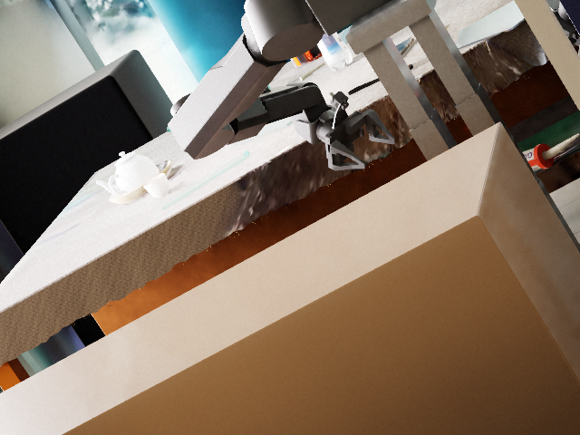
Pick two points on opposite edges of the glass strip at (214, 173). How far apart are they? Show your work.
Physical size: about 23.5 cm
Edges: (162, 206), (249, 153)
Size in pixels = sqrt((249 - 162)^2 + (206 - 153)^2) = 102 px
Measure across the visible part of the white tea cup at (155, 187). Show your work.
Physical size: about 5.3 cm
Edges: (148, 192), (167, 180)
Size in pixels = sqrt((167 - 148)^2 + (192 - 180)^2) = 22 px
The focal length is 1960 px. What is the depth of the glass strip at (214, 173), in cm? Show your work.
Depth = focal length * physical size / size in pixels = 1960 * 23.5 / 102 = 451.6 cm
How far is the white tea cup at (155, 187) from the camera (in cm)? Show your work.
Depth = focal length * physical size / size in pixels = 1960 * 5.3 / 22 = 472.2 cm
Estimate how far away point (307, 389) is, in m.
2.656
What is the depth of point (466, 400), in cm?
262.2
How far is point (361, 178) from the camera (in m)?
4.830
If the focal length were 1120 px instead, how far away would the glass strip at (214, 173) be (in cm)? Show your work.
Depth = focal length * physical size / size in pixels = 1120 * 23.5 / 102 = 258.0 cm
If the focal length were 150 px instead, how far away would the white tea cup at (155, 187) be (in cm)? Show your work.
Depth = focal length * physical size / size in pixels = 150 * 5.3 / 22 = 36.1 cm
